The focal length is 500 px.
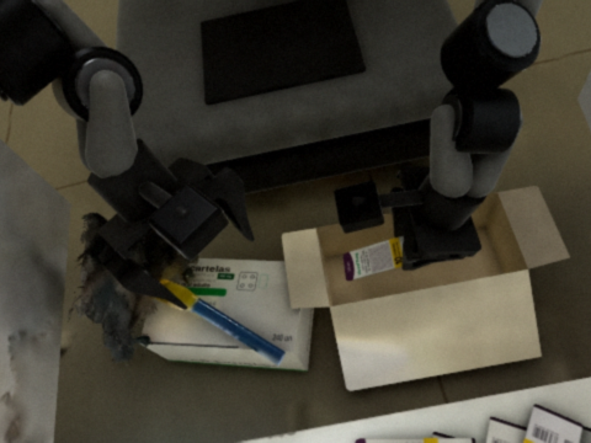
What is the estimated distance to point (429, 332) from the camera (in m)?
0.566

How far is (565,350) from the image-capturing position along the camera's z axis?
1.922 feet

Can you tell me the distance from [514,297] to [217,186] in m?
0.356

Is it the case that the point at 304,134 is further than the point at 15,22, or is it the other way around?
the point at 304,134

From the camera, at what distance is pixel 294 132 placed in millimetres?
615

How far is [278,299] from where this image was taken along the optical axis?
0.579 meters

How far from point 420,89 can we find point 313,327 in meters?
0.329

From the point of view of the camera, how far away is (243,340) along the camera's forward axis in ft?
1.768

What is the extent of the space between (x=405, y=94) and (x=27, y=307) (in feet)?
1.570

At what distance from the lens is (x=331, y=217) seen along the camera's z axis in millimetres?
726

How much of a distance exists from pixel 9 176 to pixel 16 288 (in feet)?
0.402

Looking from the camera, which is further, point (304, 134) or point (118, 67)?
point (304, 134)

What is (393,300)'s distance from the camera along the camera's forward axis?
22.18 inches

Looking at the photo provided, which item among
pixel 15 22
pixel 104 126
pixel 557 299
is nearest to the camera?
pixel 15 22

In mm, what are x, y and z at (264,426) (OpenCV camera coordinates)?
(-38, 248, 602)

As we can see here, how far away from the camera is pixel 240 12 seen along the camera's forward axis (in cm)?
67.3

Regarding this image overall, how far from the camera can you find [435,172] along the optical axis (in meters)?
0.445

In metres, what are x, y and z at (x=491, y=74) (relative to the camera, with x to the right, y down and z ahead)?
(0.159, -0.119, 0.399)

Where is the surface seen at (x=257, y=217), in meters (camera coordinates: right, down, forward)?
(-0.056, -0.006, 0.747)

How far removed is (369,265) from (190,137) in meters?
0.267

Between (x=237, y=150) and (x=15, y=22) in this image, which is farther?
(x=237, y=150)

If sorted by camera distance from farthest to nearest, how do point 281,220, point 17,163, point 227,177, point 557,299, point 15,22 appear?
point 281,220, point 557,299, point 17,163, point 227,177, point 15,22

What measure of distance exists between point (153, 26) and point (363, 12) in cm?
29.2
